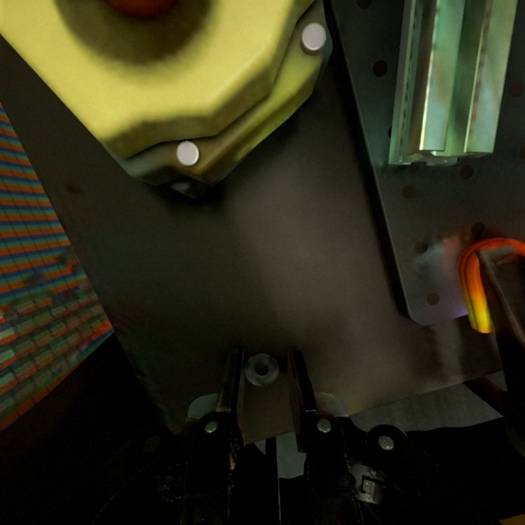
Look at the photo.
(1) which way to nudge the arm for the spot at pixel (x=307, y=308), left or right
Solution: right
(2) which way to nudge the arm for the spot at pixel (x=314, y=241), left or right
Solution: right
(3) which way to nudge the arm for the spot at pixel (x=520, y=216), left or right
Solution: right
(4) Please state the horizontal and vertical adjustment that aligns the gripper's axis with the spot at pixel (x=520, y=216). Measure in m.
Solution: right by 0.112m, up by 0.075m
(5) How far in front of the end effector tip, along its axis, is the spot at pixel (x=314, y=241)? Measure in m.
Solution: 0.017m
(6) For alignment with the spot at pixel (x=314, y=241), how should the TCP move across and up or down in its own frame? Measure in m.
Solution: right by 0.024m, up by 0.061m
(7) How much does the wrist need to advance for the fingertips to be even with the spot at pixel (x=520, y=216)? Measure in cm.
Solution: 0.6cm
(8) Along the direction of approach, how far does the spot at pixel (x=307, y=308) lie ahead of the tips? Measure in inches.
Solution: 0.4in
